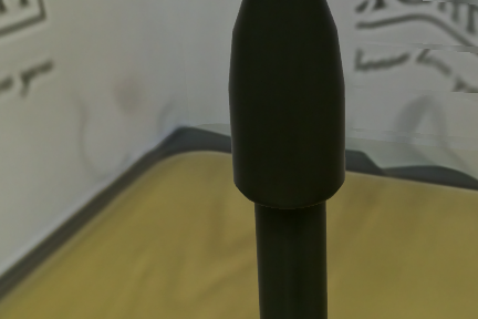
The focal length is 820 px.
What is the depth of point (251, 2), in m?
0.159
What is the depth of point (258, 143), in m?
0.163
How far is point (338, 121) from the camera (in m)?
0.167
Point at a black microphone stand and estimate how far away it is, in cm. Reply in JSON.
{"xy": [269, 156], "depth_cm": 16.3}
